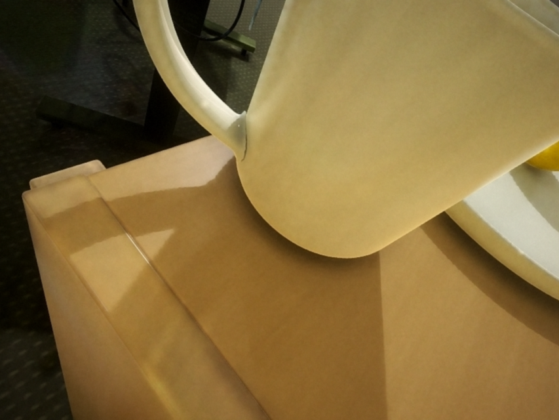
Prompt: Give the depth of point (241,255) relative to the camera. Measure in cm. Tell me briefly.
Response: Point (241,255) is at a depth of 12.5 cm.

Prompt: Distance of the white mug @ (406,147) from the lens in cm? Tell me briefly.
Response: The z-distance from the camera to the white mug @ (406,147) is 8.2 cm.

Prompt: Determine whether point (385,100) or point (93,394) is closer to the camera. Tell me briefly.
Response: Of point (93,394) and point (385,100), the one nearer the lens is point (385,100).

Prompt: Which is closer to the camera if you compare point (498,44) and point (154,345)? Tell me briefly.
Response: Out of point (498,44) and point (154,345), closest to the camera is point (498,44).

